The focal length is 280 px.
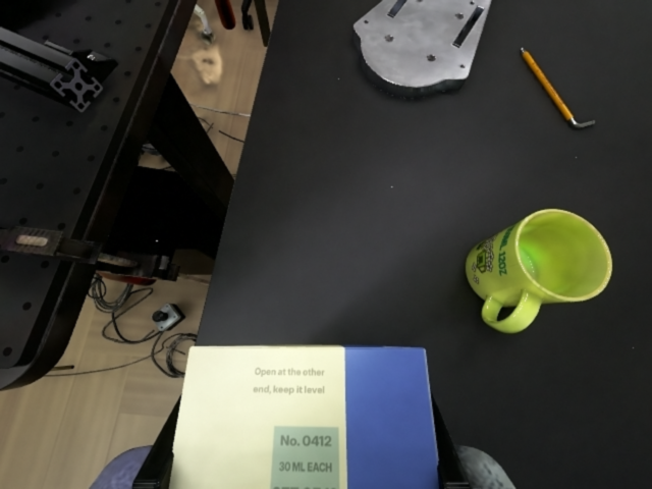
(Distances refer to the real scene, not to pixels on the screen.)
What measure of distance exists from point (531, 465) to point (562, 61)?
0.560 metres

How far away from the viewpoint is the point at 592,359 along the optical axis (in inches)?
12.46

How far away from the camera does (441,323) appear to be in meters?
0.325

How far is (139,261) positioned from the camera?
10.28 inches

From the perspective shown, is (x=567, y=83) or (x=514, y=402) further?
(x=567, y=83)

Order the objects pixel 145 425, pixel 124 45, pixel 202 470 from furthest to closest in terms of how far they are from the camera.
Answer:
pixel 145 425, pixel 124 45, pixel 202 470

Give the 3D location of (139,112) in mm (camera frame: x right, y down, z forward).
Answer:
(-174, -123, 259)

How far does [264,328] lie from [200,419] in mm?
251

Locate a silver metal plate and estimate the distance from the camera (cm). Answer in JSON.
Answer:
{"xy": [415, 32], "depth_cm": 42.4}

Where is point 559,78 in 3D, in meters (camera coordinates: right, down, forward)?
(0.360, -0.255, 0.429)

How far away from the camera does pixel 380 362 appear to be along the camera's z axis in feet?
0.267

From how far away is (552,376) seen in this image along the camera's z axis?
12.24 inches

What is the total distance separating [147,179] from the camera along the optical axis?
27.41 inches

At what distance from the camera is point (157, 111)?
0.377 metres

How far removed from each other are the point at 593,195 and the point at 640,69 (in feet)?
0.831

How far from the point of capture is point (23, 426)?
94.9cm

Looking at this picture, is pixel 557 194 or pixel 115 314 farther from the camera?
pixel 115 314

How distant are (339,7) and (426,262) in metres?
0.447

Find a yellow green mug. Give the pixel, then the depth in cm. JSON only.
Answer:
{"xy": [551, 262], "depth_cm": 31.1}
